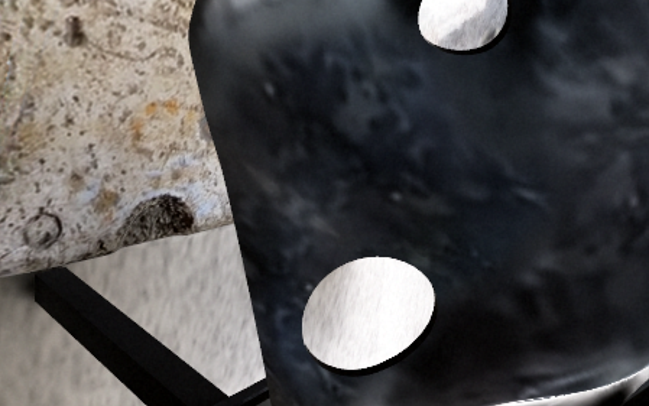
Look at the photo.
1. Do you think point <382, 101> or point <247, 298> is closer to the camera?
point <382, 101>
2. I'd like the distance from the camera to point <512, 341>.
14.4 centimeters
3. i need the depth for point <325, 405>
16.0 centimeters
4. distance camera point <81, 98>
31.3 centimeters
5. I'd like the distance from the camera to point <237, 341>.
112.5 centimeters
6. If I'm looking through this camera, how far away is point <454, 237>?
13.8 centimeters
